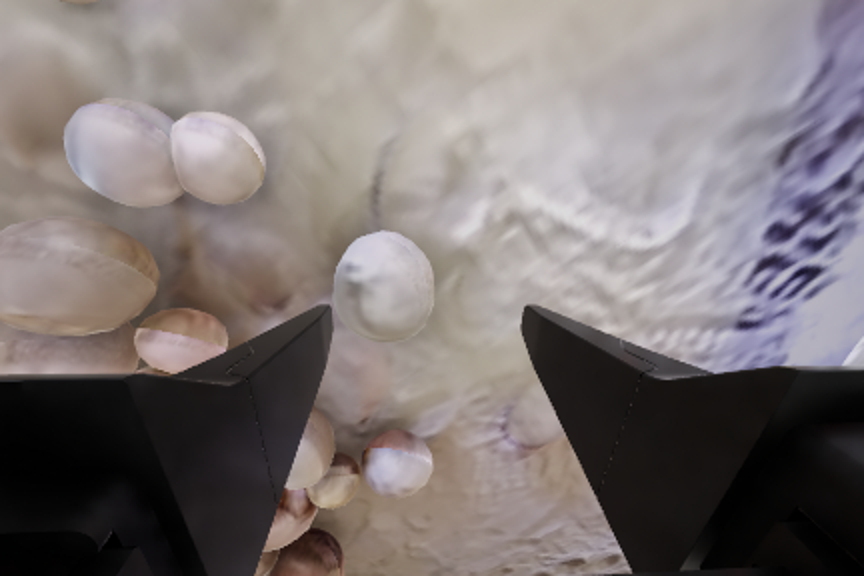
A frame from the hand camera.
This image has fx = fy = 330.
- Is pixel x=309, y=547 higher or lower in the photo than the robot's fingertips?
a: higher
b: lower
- b: lower
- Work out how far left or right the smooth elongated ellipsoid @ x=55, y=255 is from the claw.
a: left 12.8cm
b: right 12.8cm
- a: left 12.8cm
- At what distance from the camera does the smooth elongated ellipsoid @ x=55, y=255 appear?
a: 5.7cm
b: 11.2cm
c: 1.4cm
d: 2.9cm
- b: 11.2cm
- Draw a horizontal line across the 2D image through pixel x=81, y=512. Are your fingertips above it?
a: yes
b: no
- a: yes
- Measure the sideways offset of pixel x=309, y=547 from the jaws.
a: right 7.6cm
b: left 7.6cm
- b: left 7.6cm
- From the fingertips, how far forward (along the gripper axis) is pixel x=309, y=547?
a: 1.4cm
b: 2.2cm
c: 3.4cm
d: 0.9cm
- c: 3.4cm
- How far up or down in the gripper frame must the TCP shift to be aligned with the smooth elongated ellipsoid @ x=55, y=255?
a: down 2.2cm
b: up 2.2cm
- b: up 2.2cm
